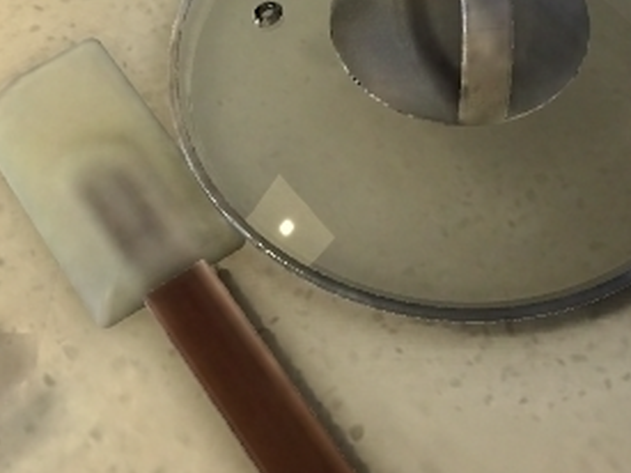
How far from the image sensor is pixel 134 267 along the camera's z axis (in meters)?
0.321

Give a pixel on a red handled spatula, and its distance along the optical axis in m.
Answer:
[49, 138], 0.345 m

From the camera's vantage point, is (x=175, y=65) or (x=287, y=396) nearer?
(x=287, y=396)

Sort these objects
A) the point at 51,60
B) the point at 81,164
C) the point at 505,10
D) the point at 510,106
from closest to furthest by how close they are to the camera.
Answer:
the point at 505,10 → the point at 510,106 → the point at 81,164 → the point at 51,60

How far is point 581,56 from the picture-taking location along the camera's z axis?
0.326 meters

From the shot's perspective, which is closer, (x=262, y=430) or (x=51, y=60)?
(x=262, y=430)

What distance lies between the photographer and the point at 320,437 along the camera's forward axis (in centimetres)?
29.8

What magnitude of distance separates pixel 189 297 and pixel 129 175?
44mm

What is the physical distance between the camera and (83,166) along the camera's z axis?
0.339 m

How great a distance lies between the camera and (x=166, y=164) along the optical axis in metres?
0.339

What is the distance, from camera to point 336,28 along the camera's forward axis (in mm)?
332

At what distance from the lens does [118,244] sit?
1.064 feet

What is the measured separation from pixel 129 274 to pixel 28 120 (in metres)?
0.065

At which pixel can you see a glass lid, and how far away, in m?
(372, 136), 0.319 m

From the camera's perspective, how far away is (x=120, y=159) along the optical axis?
1.115 feet

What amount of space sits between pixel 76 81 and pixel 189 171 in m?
0.050

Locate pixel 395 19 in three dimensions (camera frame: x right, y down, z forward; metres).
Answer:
(0.023, -0.062, 0.330)

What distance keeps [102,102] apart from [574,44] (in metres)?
0.140

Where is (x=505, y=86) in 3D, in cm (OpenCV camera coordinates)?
(5.0, -3.9, 30.6)
